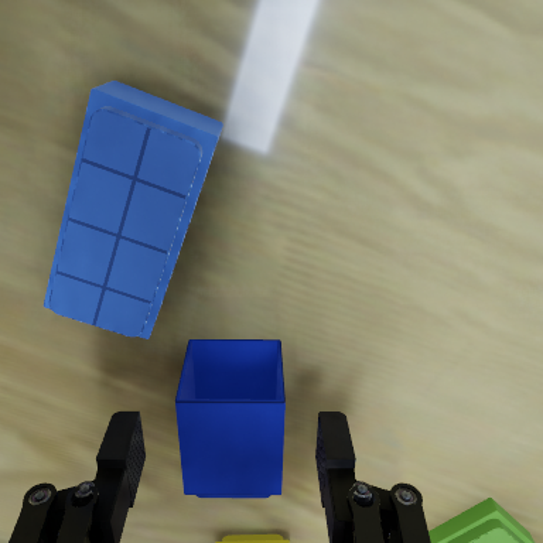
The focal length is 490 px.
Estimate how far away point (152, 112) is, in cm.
11.7
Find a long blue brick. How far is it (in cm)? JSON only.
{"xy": [127, 156], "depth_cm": 11.7}
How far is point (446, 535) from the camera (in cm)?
20.4
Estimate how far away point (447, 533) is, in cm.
20.4
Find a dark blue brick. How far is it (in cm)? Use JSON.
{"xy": [229, 390], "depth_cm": 17.6}
